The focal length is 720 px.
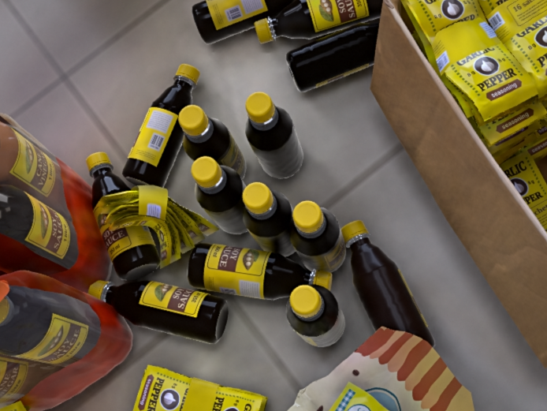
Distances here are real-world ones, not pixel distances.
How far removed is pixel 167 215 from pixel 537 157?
450 mm

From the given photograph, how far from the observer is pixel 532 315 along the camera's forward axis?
73.2cm

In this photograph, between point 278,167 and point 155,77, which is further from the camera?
point 155,77

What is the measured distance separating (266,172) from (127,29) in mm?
321

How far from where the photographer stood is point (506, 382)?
837 mm

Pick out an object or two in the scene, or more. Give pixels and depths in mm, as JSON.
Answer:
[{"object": "sauce bottle", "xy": [221, 269], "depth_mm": 875}, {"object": "brown cardboard packing box", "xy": [472, 176], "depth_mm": 720}]

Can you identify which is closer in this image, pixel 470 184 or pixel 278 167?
pixel 470 184

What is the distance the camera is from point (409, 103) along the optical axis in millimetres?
789

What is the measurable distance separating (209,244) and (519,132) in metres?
0.387

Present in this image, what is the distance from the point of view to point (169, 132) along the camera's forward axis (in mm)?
949

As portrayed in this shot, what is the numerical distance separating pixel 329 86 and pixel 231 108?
139 mm

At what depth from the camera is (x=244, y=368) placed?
89.3cm

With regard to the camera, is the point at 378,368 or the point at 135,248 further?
the point at 135,248

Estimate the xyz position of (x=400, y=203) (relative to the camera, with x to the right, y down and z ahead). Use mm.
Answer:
(162, -2, 921)

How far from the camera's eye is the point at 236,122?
0.994 m

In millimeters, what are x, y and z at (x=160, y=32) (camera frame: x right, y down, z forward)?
(-164, -251, 1058)

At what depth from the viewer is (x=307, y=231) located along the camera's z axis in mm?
763

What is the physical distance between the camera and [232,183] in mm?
828
